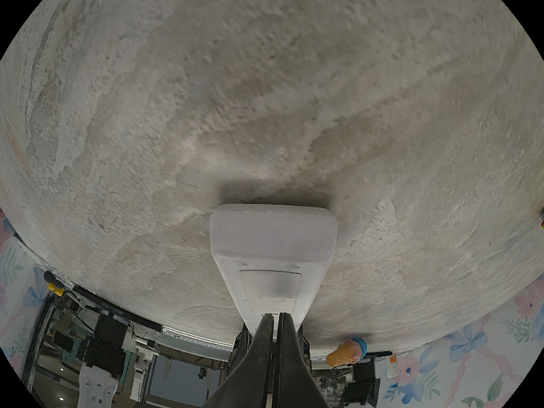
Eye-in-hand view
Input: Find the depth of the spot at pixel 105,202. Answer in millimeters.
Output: 94
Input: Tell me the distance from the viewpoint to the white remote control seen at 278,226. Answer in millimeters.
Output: 73
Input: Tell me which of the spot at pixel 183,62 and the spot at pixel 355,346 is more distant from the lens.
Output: spot at pixel 355,346
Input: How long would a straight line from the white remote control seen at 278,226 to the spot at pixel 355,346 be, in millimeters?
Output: 271
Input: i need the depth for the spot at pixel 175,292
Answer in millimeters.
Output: 166
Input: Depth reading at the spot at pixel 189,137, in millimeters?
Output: 68
